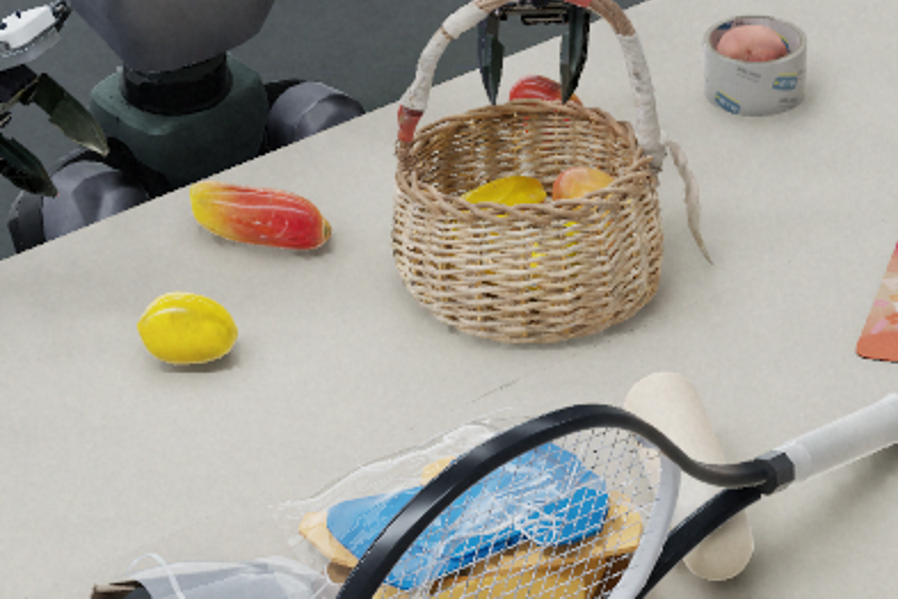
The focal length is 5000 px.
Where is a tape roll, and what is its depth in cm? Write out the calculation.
Location: (766, 99)
Edge pixels: (703, 66), (806, 66)
Size in the image = 806 - 703 = 103 px
Real size ≈ 8.4 cm
Depth = focal length * real size / size in the image = 5000 * 8.4 / 103 = 407.8 cm
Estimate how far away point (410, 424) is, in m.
3.704
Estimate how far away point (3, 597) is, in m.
3.516
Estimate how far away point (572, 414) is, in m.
3.247
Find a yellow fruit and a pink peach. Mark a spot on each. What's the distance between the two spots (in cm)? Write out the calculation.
Yellow fruit: pixel (167, 337), depth ≈ 375.1 cm
Pink peach: pixel (750, 37), depth ≈ 409.5 cm
Gap in the image plane ≈ 49.3 cm
Depth gap = 409.5 - 375.1 = 34.4 cm
Total distance = sqrt(gap in the image plane^2 + depth gap^2) = sqrt(49.3^2 + 34.4^2) = 60.1 cm
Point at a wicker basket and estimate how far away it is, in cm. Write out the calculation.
Location: (636, 270)
Edge pixels: (461, 9), (589, 333)
Size in the image = sqrt((589 - 461)^2 + (333 - 9)^2) = 348 px
Real size ≈ 26.7 cm
Depth = focal length * real size / size in the image = 5000 * 26.7 / 348 = 383.6 cm
